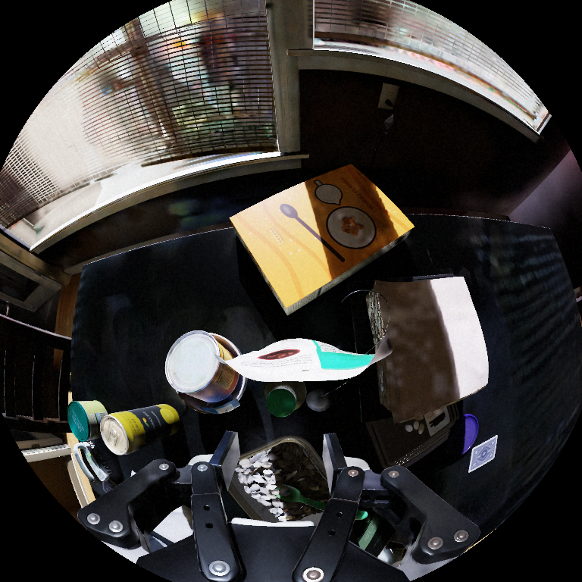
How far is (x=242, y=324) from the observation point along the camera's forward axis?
1.147 feet

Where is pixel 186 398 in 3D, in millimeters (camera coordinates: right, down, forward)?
(-150, 153, 259)

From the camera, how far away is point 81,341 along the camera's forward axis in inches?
13.38

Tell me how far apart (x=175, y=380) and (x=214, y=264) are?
22.8 centimetres

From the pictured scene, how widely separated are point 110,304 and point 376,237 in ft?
1.86

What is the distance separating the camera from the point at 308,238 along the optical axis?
343 mm

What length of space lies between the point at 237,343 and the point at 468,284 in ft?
1.59

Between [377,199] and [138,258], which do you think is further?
[138,258]

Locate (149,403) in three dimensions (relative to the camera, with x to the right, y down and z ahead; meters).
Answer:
(-0.261, 0.208, 0.303)

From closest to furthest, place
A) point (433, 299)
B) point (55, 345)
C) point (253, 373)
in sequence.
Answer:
point (253, 373)
point (433, 299)
point (55, 345)

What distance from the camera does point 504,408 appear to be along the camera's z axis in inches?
10.25

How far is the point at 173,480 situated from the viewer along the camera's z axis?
6.2 centimetres

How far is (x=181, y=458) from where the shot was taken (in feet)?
0.88

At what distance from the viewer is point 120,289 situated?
0.38 m

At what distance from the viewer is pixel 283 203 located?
36.6 cm

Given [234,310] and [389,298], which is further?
[234,310]

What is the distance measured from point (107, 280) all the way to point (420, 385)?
2.119ft
